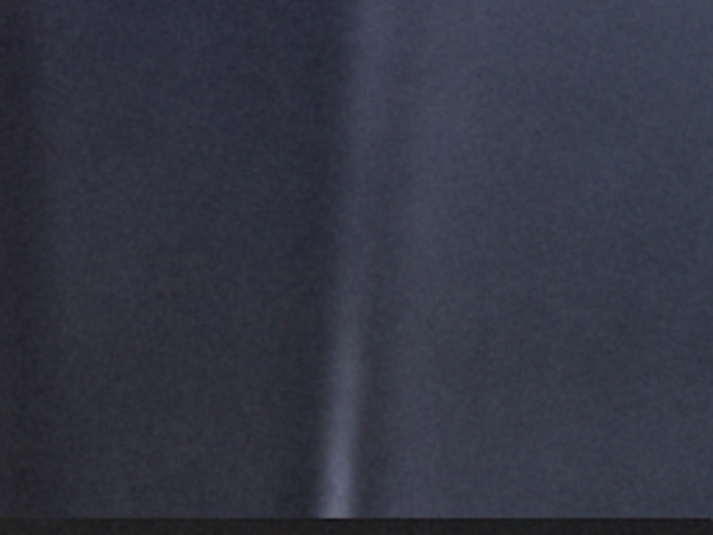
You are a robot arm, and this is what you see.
Input: Pixel (x=228, y=322) is how far from the camera?
Output: ~0.121 metres
Input: Distance of pixel (x=384, y=392) from the lens?
Output: ~0.123 metres
Input: What's the as-the-crow-flies distance from pixel (x=331, y=306) to pixel (x=370, y=322)?
Output: ~0.003 metres
Input: At what distance from the camera does pixel (x=370, y=322) appear?
Output: ~0.121 metres
Input: Please report the distance between the lens and pixel (x=126, y=464).
Output: ~0.128 metres
